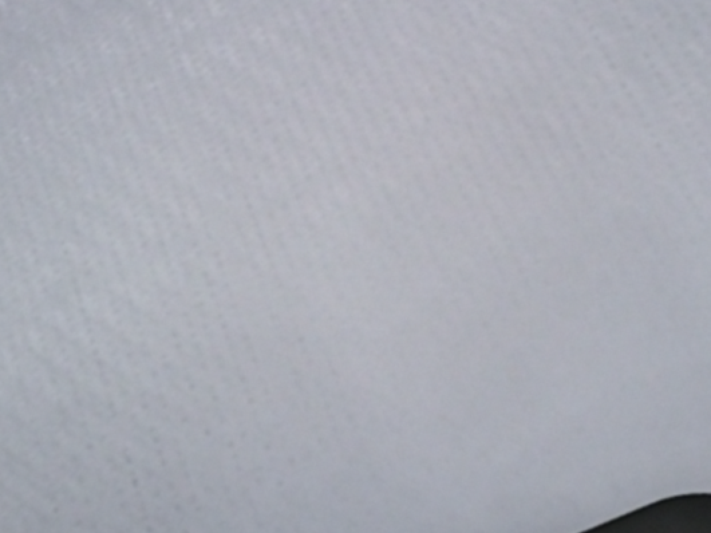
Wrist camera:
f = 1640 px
distance camera point (315, 514)
(in centimeters) Tell me briefly.
Answer: It's about 20.3 centimeters away.
Please give distance of point (40, 376) from point (86, 510). (in centimeters) Tell me briefly.
Answer: Roughly 2.1 centimeters.
Check whether the distance from the camera to point (40, 376) exceeds 10 centimeters. True or false?
Answer: true
How far from the camera would you say point (706, 237) is, in centimeters? Tell me briefly.
Answer: Somewhere near 21.0 centimeters.
Based on this photo, what's the distance between point (229, 413) and point (435, 141), in centimeters? Tell me briefly.
Answer: Estimated: 4.8 centimeters.
How far back from the lens is point (229, 413), in centimeters? Tell me briefly.
Answer: Point (229, 413) sits about 21.2 centimeters away.
What's the distance to point (435, 141) from the camera position, in centimeters? Tell me briefly.
Answer: Its depth is about 22.6 centimeters.
